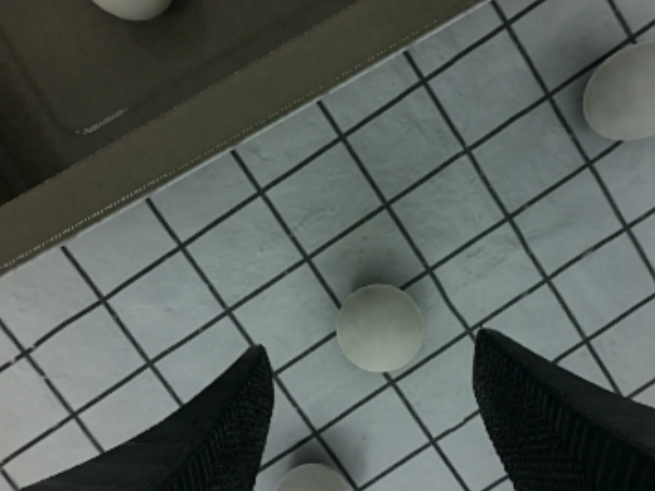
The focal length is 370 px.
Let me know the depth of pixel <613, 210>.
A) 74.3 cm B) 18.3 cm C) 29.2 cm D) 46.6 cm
B)
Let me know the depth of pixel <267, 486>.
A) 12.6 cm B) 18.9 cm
B)
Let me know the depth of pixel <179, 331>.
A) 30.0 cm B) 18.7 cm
B)
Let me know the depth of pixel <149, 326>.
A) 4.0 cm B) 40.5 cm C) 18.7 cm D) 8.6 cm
C)
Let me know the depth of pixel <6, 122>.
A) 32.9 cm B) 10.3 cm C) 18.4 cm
C)
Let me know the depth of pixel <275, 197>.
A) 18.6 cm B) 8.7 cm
A)
